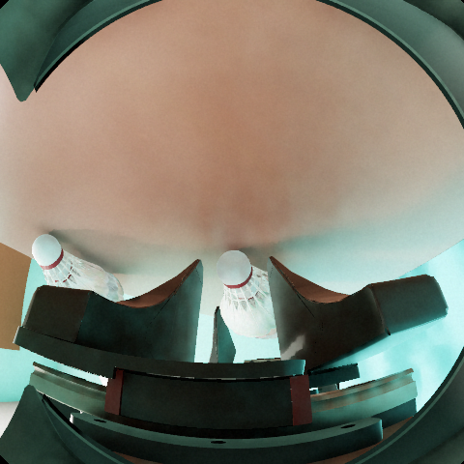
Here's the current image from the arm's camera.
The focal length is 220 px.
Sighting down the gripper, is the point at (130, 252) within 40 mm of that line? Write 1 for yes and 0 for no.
0
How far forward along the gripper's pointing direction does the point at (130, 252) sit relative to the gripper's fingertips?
9 mm
